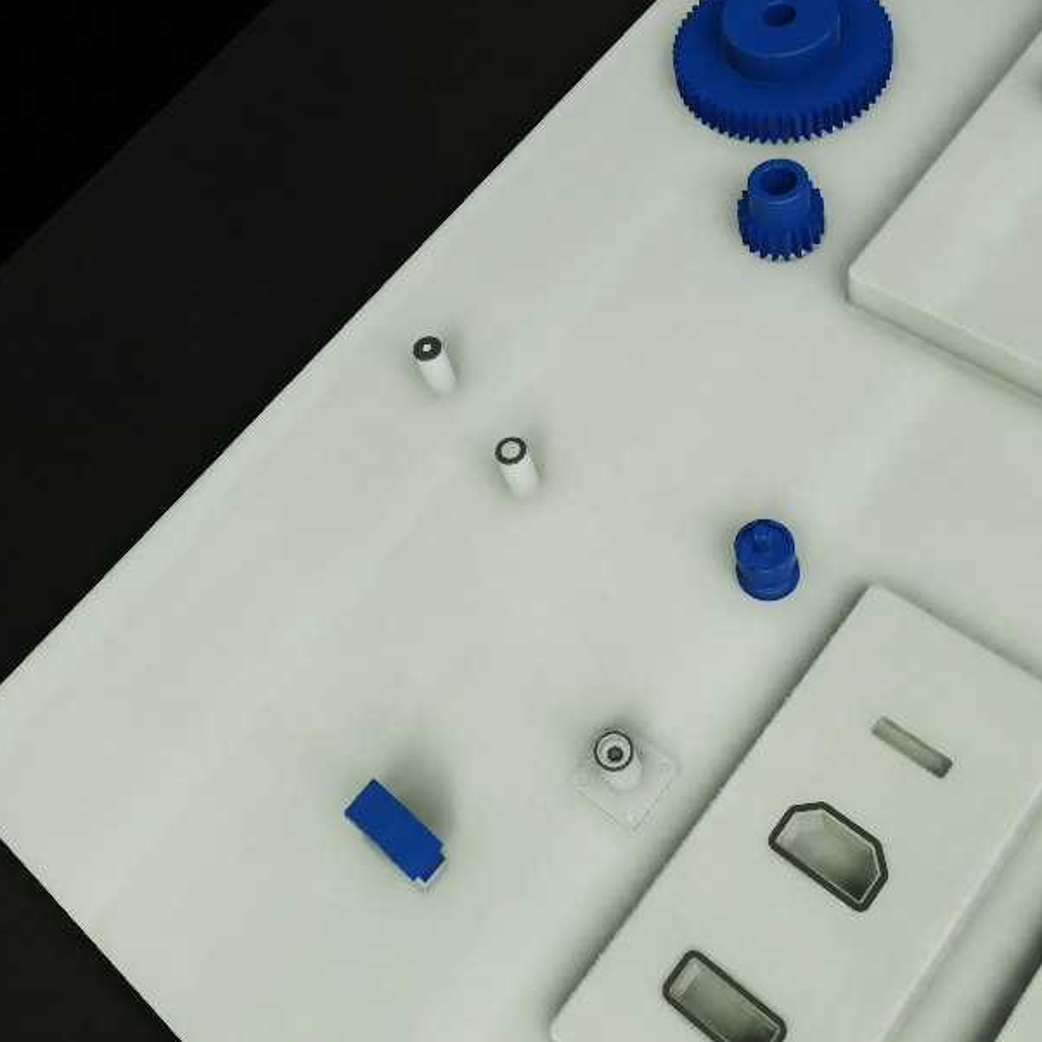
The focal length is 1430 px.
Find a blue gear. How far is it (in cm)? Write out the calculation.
Position in the image: (779, 199)
Endpoints: (781, 159), (781, 254)
Size in pixels = 254 - 159 = 95 px
Real size ≈ 2.5 cm
Distance = focal length × real size / size in pixels = 1430 × 2.5 / 95 = 37.6 cm
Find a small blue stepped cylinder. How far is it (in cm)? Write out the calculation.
Position in the image: (758, 559)
Endpoints: (764, 519), (769, 600)
Size in pixels = √((769 - 764)² + (600 - 519)²) = 81 px
Real size ≈ 1.9 cm
Distance = focal length × real size / size in pixels = 1430 × 1.9 / 81 = 33.5 cm
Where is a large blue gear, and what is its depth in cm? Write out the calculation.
Position in the image: (831, 63)
Endpoints: (673, 56), (892, 56)
Size in pixels = 892 - 673 = 219 px
Real size ≈ 6.1 cm
Distance = focal length × real size / size in pixels = 1430 × 6.1 / 219 = 39.8 cm
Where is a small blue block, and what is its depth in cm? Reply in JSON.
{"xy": [419, 862], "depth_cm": 29.7}
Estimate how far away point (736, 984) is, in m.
0.274
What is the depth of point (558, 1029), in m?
0.276
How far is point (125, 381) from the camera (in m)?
0.416
